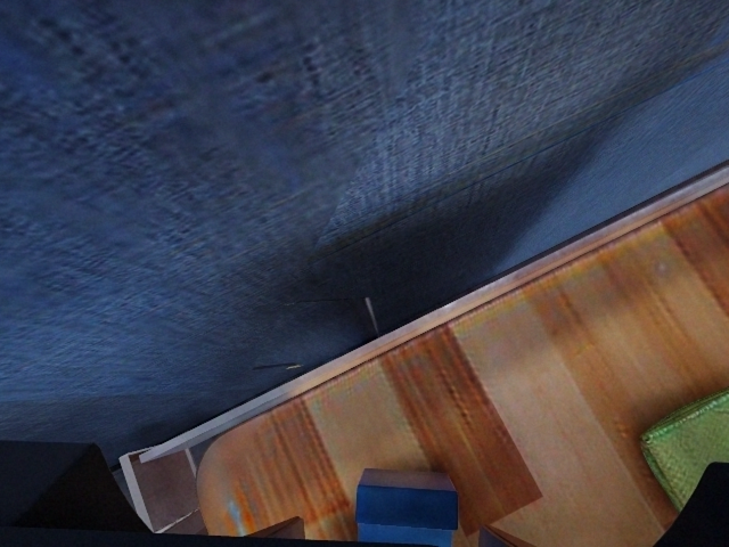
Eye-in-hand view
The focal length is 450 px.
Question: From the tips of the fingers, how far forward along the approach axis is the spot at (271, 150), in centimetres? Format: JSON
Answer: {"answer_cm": 2.9}

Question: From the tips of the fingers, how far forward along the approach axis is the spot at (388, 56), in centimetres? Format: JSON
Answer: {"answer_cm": 2.5}

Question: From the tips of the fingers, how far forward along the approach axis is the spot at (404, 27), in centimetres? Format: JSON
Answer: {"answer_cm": 2.0}

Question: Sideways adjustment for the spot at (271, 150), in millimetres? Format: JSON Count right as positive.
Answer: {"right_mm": -38}

